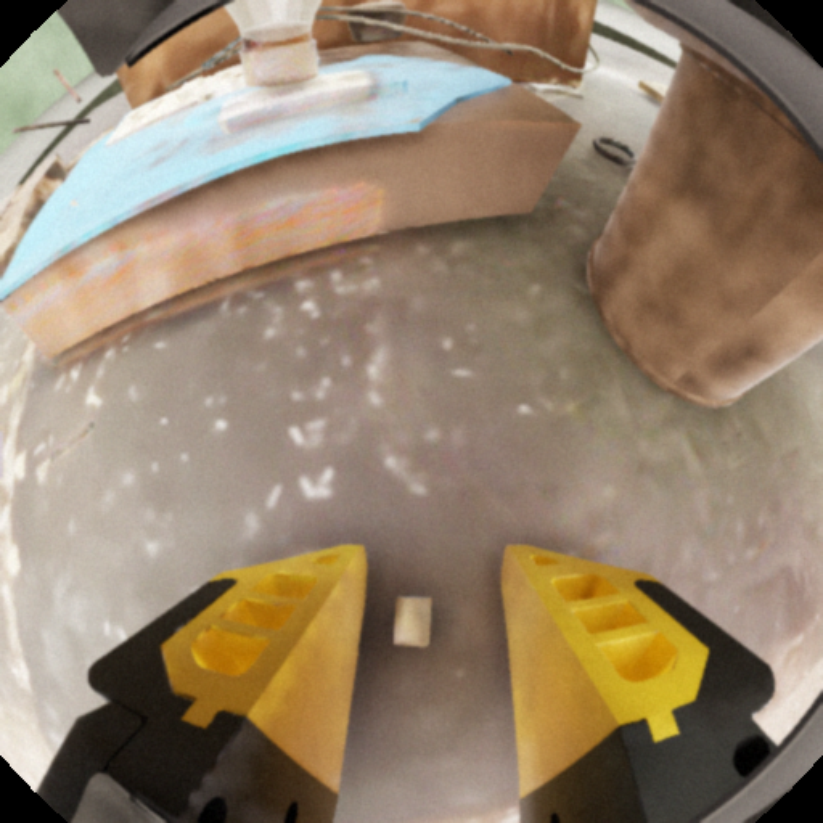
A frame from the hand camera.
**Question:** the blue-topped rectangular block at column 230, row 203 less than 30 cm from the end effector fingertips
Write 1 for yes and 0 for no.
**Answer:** 1

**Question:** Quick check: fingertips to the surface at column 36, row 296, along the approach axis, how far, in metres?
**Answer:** Around 0.024 m to go.

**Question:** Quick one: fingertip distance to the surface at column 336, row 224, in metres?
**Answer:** 0.116 m.

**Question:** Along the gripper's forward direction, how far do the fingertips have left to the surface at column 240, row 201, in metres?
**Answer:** About 0.048 m, forward only.

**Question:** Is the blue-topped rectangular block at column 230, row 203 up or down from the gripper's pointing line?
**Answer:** Move up.

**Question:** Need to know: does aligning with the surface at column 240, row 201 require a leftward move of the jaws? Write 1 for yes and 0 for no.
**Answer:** 1

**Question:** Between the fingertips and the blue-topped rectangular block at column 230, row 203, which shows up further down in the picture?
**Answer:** The fingertips are further down in the picture.

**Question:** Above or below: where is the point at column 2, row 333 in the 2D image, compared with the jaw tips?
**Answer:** In the 2D image, the point at column 2, row 333 is above the jaw tips.

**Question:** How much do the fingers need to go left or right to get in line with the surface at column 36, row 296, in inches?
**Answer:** 6.3 in left.

